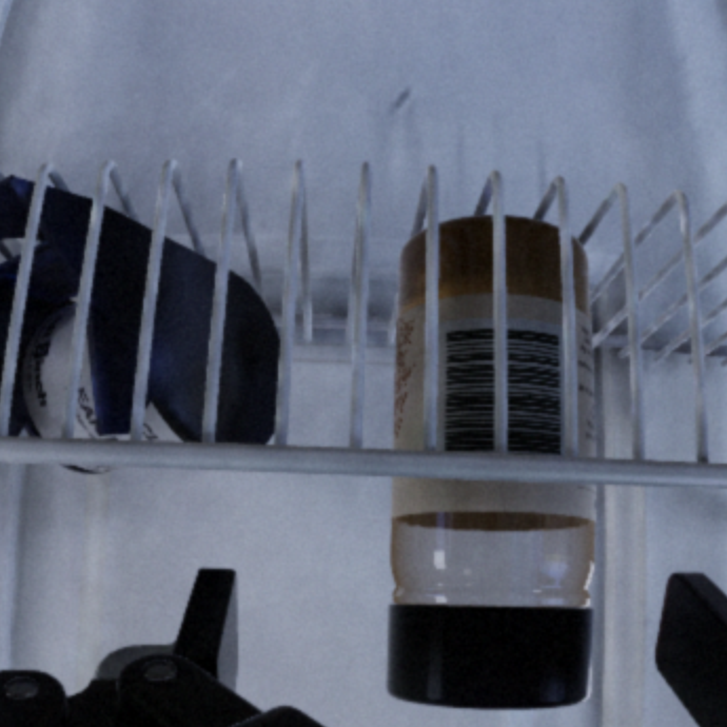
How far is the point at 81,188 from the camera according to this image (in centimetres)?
29.1

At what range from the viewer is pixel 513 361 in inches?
6.51

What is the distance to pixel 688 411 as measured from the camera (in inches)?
10.83

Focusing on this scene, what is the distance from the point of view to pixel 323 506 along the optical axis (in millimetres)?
264

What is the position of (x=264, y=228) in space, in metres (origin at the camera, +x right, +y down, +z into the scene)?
(-0.034, -0.047, 0.288)

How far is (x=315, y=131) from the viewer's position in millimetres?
300

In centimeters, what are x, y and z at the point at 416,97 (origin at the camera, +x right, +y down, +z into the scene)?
(2.0, -10.0, 30.6)

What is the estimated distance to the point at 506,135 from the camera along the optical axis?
30.3cm

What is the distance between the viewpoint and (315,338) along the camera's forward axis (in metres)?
0.286

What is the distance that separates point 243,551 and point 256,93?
16.7 centimetres

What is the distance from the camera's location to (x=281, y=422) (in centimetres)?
14.7

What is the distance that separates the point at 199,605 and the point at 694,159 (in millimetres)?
262

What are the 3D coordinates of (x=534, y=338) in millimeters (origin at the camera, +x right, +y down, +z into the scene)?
(34, -5, 167)

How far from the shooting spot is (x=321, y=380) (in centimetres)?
27.6
